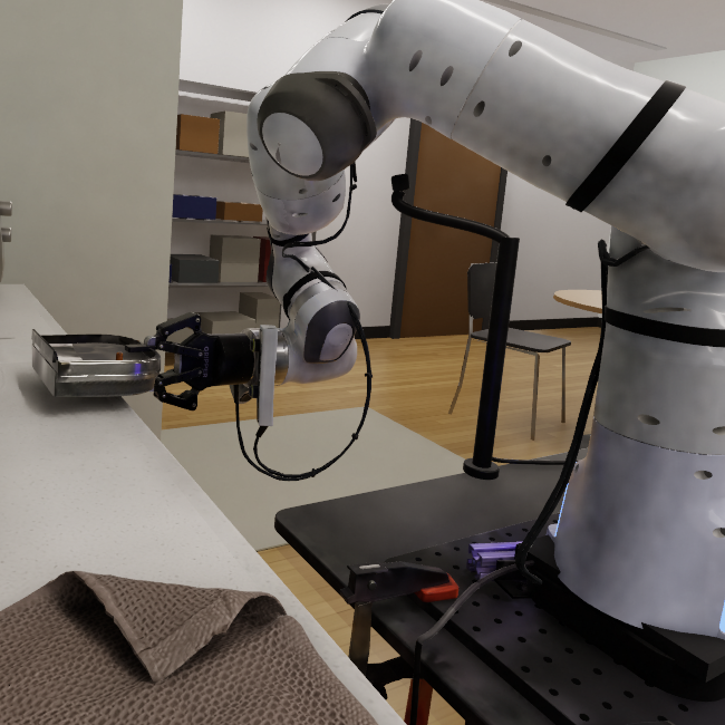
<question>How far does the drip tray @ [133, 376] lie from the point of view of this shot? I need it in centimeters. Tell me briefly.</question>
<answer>I'd estimate 76.7 centimetres.</answer>
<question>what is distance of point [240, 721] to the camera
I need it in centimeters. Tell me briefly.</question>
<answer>Depth: 35.7 centimetres.</answer>
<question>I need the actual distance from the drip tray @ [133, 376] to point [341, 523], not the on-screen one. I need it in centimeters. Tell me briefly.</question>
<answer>Around 29.7 centimetres.</answer>
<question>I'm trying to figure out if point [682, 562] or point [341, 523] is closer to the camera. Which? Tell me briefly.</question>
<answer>Point [682, 562] sits closer.</answer>
